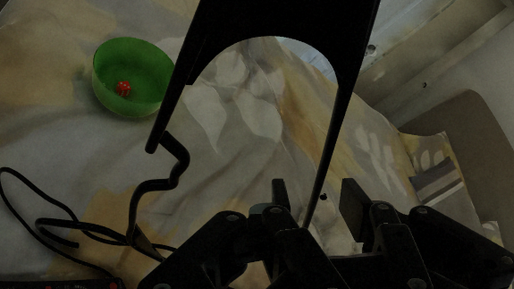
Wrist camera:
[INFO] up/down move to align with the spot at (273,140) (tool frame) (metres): down: 0.06
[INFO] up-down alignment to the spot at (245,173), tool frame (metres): down: 0.09
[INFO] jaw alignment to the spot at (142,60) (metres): left: 0.20 and up: 0.09
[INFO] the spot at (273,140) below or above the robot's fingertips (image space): above
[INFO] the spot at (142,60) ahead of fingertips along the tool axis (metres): 0.26
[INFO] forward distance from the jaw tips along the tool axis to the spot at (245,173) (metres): 0.28
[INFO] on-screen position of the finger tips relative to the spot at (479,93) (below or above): below
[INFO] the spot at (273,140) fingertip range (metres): 0.37
